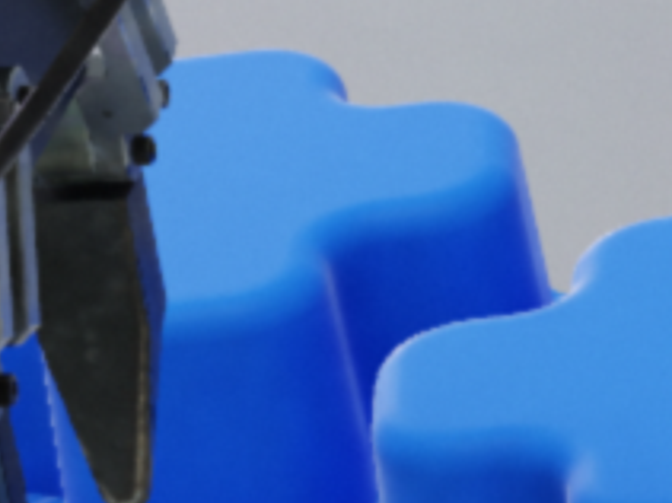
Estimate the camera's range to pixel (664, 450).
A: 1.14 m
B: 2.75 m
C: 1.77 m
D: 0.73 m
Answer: A: 1.14 m
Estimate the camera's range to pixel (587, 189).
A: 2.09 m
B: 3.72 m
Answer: A: 2.09 m
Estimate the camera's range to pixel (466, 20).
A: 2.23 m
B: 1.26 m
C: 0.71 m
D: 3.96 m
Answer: A: 2.23 m
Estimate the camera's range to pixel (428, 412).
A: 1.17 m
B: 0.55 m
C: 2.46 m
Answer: A: 1.17 m
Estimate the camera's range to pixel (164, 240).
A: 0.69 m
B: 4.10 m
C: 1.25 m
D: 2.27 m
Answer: C: 1.25 m
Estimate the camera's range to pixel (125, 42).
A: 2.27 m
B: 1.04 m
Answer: B: 1.04 m
